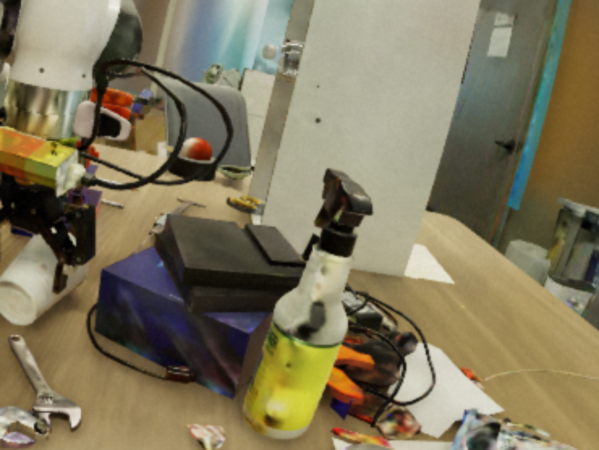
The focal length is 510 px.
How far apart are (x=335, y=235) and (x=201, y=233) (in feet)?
0.717

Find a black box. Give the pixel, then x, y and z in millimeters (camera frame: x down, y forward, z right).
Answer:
(206,245), at (23, 551, -102)

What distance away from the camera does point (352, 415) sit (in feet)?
1.691

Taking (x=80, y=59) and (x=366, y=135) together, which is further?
(x=366, y=135)

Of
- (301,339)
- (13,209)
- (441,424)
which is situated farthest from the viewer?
(441,424)

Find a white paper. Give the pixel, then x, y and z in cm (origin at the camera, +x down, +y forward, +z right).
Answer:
(449, 394), at (21.0, 58.7, 18.5)

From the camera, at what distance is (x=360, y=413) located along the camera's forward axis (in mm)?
517

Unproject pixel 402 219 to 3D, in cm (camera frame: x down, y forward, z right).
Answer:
(-0.9, 92.9, 19.0)

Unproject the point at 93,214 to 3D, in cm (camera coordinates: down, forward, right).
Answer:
(-0.9, 48.5, -20.8)

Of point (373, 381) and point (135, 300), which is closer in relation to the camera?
point (135, 300)

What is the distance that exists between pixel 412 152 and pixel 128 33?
0.546 metres

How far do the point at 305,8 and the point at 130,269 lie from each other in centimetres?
77.2

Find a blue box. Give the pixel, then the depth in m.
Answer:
(152, 297), 0.500 m

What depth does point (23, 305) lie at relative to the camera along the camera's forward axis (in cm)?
48.9

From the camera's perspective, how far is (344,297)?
0.741 metres

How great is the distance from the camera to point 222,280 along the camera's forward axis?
0.503 m

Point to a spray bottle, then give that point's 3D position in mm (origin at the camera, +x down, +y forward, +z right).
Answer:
(301, 368), at (124, 429, 3)

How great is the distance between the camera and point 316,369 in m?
0.433

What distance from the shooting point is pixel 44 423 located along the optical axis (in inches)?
14.04

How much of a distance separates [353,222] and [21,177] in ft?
0.908

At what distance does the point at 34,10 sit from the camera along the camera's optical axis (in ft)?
1.262
